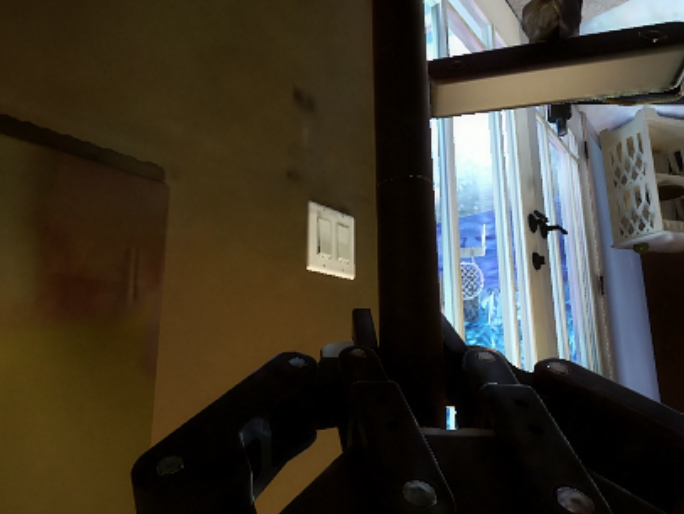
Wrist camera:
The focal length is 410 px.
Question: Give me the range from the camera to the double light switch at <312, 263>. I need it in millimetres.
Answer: Relative to the camera, the double light switch at <312, 263> sits at a depth of 653 mm.

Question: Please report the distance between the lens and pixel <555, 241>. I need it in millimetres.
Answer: From where the picture was taken, pixel <555, 241> is about 1762 mm away.

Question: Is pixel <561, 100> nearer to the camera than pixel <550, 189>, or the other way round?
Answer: The nearer to the camera, of pixel <550, 189> and pixel <561, 100>, is pixel <561, 100>.

